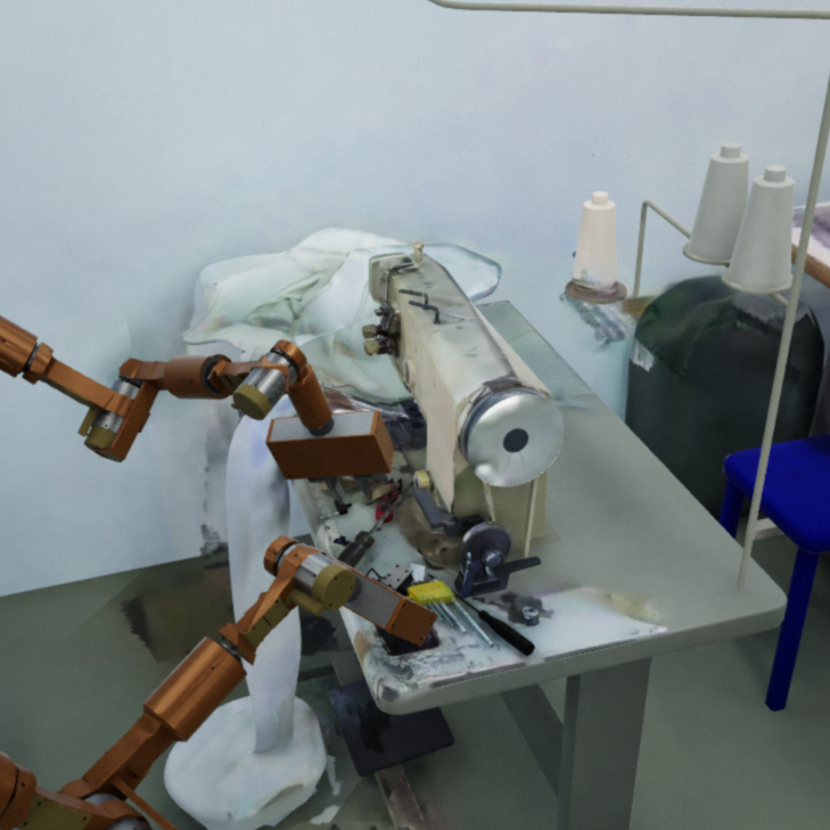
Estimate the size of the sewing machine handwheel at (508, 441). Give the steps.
Actual size ≈ 13.2 cm
Edge pixels: (476, 474), (549, 400)
Size in the image = √((549 - 476)² + (474 - 400)²) = 104 px
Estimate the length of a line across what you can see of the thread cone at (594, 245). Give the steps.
Actual size ≈ 13.6 cm
Edge pixels: (594, 192), (594, 290)
Size in the image = 290 - 192 = 98 px
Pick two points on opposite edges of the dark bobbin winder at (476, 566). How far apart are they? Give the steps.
Actual size ≈ 10.0 cm
Edge pixels: (454, 583), (513, 540)
Size in the image = √((513 - 454)² + (583 - 540)²) = 73 px
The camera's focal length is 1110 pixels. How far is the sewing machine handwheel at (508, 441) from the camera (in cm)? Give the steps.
Distance from the camera = focal length · actual size / size in the image = 1110 · 13.2 / 104 = 140.9 cm
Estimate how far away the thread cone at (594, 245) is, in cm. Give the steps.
Distance from the camera = focal length · actual size / size in the image = 1110 · 13.6 / 98 = 154.0 cm
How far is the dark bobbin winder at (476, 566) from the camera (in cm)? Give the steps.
Distance from the camera = focal length · actual size / size in the image = 1110 · 10.0 / 73 = 152.1 cm
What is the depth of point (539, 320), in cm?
285.8
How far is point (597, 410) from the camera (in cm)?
189.8
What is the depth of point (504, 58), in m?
2.45
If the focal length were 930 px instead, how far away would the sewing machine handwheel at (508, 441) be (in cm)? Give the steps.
Distance from the camera = focal length · actual size / size in the image = 930 · 13.2 / 104 = 118.0 cm
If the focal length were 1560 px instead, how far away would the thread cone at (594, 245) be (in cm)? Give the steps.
Distance from the camera = focal length · actual size / size in the image = 1560 · 13.6 / 98 = 216.5 cm
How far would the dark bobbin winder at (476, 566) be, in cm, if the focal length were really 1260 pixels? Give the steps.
Distance from the camera = focal length · actual size / size in the image = 1260 · 10.0 / 73 = 172.6 cm
